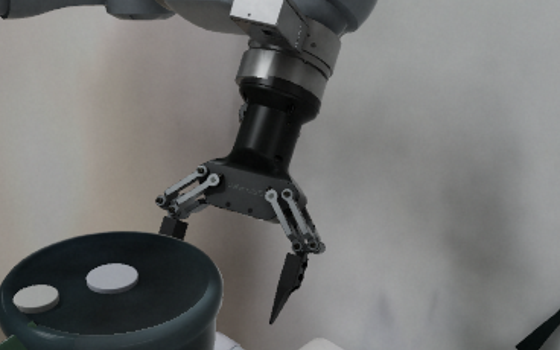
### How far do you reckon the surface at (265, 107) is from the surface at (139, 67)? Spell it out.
seven hundred sixty-eight millimetres

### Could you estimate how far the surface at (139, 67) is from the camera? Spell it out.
one thousand one hundred eighty-three millimetres

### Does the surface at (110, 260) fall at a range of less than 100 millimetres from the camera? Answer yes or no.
no

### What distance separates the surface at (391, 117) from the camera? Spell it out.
seven hundred ninety-nine millimetres

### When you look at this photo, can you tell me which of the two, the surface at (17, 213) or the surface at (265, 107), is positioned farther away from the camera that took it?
the surface at (17, 213)

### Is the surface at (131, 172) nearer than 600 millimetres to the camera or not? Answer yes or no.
no

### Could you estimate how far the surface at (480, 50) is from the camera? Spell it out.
six hundred eighty-eight millimetres

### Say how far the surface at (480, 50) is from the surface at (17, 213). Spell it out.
one thousand four hundred sixty-seven millimetres

